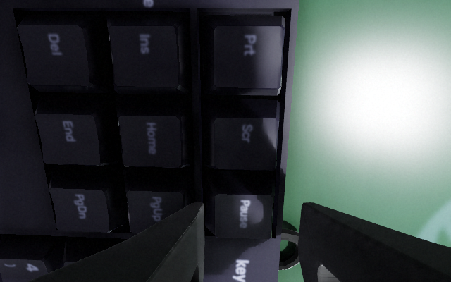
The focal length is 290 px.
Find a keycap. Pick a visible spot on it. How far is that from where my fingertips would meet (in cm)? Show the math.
Where the fingertips would meet: at (251, 226), depth ~ 7.2 cm
Keycap: at (242, 218), depth ~ 7.3 cm
Forward = object depth - fingertip depth = 7.3 - 7.2 = 0.1 cm
Right of the fingertips ~ -0.2 cm
Down from the fingertips ~ -0.2 cm
Straight-line distance = sqrt(forward**2 + right**2 + down**2) = sqrt(0.1**2 + (-0.2)**2 + (-0.2)**2) = 0.3 cm
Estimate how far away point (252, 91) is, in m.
0.066
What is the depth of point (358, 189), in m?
0.098
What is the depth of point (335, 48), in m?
0.085
